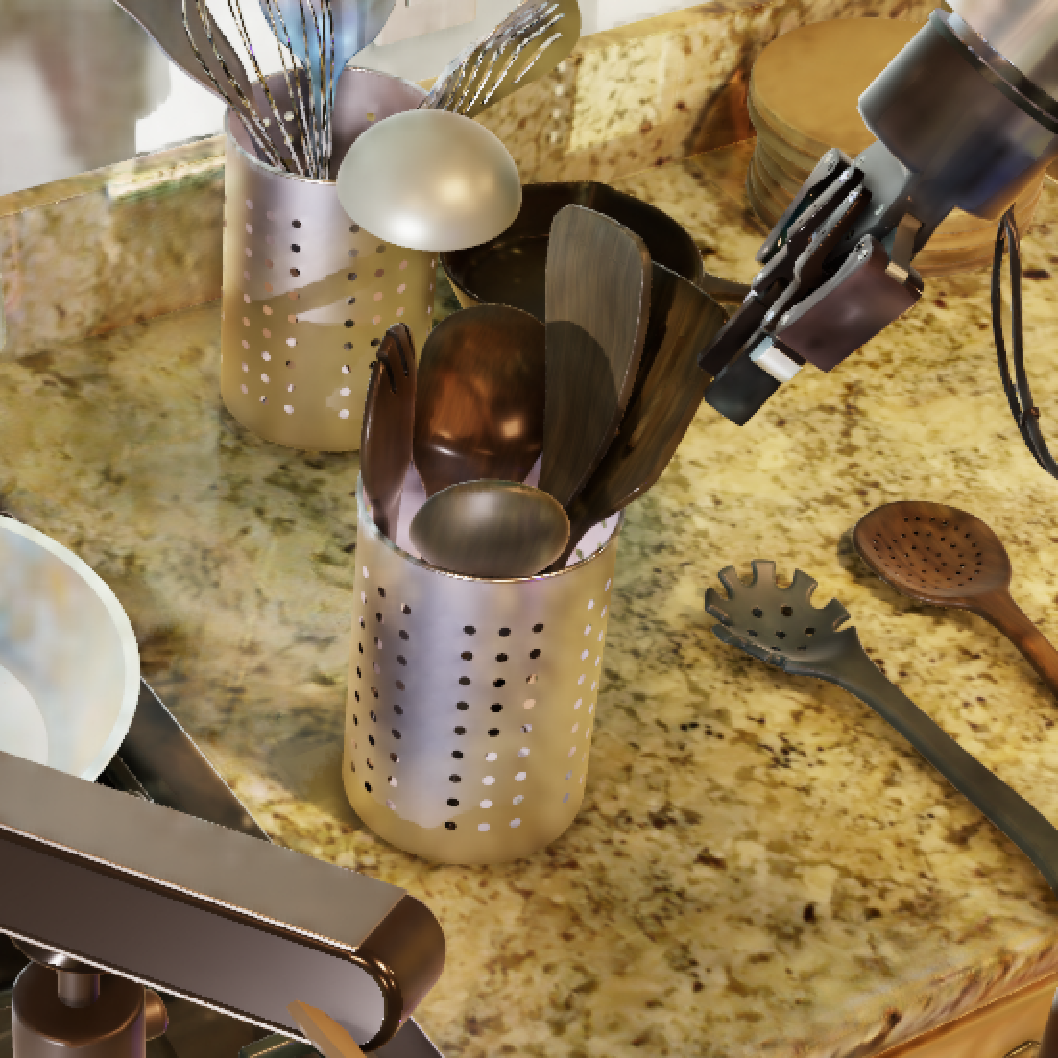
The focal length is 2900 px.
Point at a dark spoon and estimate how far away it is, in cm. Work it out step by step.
Position in the image: (500, 511)
Edge pixels: (408, 529), (569, 529)
Span in pixels = 569 - 408 = 161 px
True span ≈ 6.9 cm
Distance from the camera = focal length * true span / span in pixels = 2900 * 6.9 / 161 = 124.3 cm
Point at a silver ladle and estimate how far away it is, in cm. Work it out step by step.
Position in the image: (398, 173)
Edge pixels: (336, 180), (519, 180)
Span in pixels = 519 - 336 = 183 px
True span ≈ 9.0 cm
Distance from the camera = focal length * true span / span in pixels = 2900 * 9.0 / 183 = 142.6 cm
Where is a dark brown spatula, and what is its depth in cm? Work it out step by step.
Position in the image: (584, 262)
Edge pixels: (591, 474), (601, 213)
Span in pixels = sqrt((601 - 591)^2 + (474 - 213)^2) = 261 px
True span ≈ 11.7 cm
Distance from the camera = focal length * true span / span in pixels = 2900 * 11.7 / 261 = 130.0 cm
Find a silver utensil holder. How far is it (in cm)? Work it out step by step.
Position in the image: (552, 719)
Edge pixels: (349, 649), (598, 686)
Span in pixels = sqrt((598 - 349)^2 + (686 - 649)^2) = 252 px
True span ≈ 11.6 cm
Distance from the camera = focal length * true span / span in pixels = 2900 * 11.6 / 252 = 133.5 cm
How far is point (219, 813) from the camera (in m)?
1.375
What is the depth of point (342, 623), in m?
1.497
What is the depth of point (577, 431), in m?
1.300
